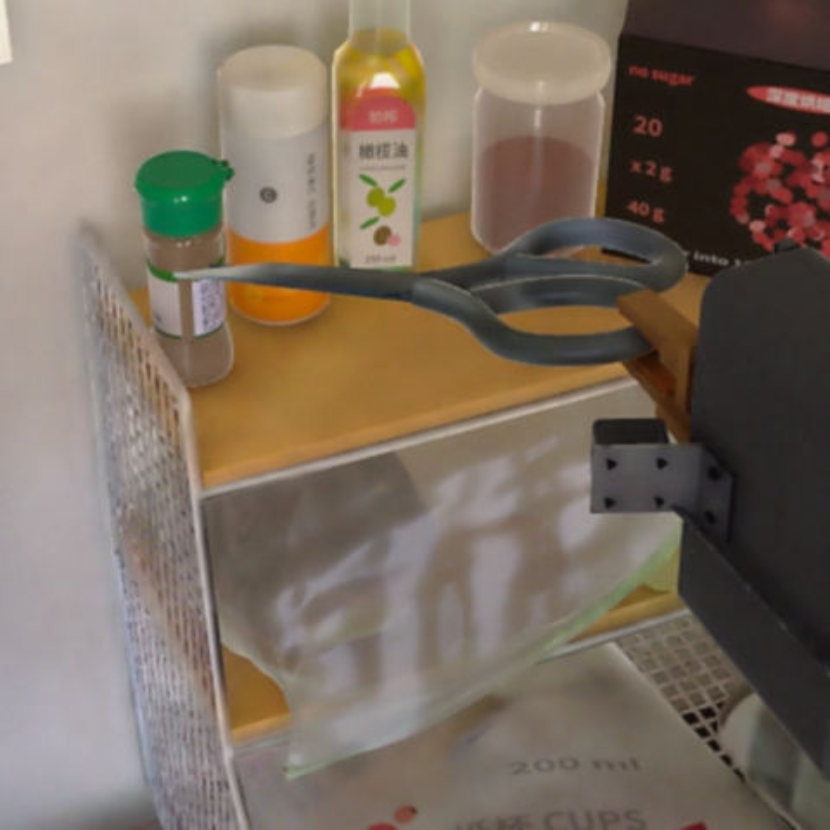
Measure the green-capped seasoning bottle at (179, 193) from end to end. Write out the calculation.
Physical span ≈ 3.8 cm
Opposite edges: (138, 193), (223, 193)
Span in the image = 223 - 138 = 85 px
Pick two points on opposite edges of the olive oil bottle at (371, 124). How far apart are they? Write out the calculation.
Physical span ≈ 4.5 cm
Opposite edges: (332, 124), (424, 124)
Span in the image = 424 - 332 = 92 px
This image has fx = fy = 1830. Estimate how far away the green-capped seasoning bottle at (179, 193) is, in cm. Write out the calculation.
Depth = focal length · physical span / span in the image = 1830 · 3.8 / 85 = 81.8 cm
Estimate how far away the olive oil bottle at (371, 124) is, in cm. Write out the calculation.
Depth = focal length · physical span / span in the image = 1830 · 4.5 / 92 = 89.5 cm
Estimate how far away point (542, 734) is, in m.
1.010
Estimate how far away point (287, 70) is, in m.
0.853
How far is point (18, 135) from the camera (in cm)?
88.8
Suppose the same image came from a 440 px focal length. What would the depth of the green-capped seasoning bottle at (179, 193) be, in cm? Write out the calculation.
Depth = focal length · physical span / span in the image = 440 · 3.8 / 85 = 19.7 cm
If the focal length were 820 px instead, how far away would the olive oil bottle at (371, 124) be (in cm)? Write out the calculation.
Depth = focal length · physical span / span in the image = 820 · 4.5 / 92 = 40.1 cm
